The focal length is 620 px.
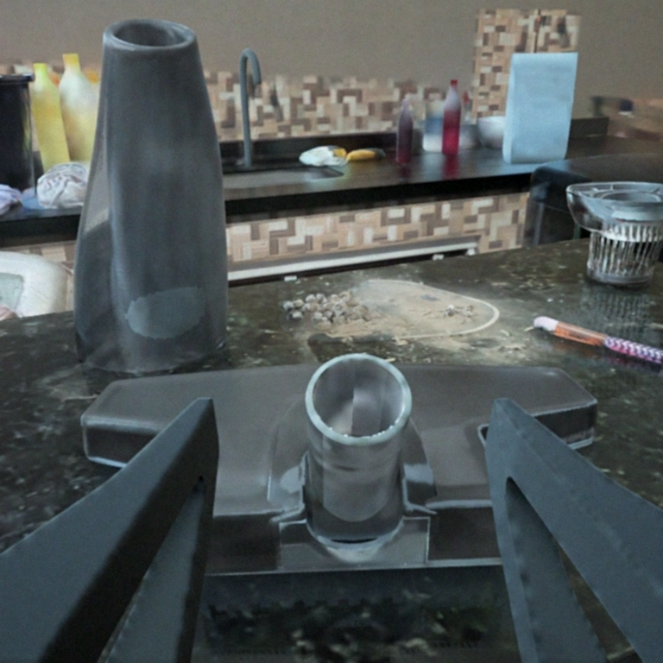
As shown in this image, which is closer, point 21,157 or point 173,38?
point 173,38

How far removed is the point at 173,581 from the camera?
103 millimetres

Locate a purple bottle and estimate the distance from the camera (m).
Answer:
[406,133], 1.810 m

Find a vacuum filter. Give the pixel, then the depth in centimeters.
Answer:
[636, 205], 44.9 centimeters

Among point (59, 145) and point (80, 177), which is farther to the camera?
point (59, 145)

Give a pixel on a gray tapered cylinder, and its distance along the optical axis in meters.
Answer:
[147,257], 0.340 meters

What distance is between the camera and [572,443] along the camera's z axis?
0.27 meters

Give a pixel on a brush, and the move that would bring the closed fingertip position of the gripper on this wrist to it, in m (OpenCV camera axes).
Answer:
(547, 327), offset (0.135, -0.020, 0.278)

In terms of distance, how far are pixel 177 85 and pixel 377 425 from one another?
19.8 centimetres

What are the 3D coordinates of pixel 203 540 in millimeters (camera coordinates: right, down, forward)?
(-23, 37, 111)

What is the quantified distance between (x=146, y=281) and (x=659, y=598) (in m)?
0.32

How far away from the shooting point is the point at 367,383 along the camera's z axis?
0.18 m

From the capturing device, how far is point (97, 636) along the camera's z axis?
0.217ft

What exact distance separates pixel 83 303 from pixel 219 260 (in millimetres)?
82

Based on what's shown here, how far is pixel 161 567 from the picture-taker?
4.11 inches

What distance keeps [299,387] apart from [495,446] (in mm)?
179

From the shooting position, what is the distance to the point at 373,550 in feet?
0.68

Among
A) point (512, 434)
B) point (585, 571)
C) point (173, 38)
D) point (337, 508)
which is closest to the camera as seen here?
point (585, 571)

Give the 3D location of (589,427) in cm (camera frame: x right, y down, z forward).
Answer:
(11.3, 4.2, 27.3)

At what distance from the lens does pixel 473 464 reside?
22.3cm

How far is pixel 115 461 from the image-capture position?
0.27 m
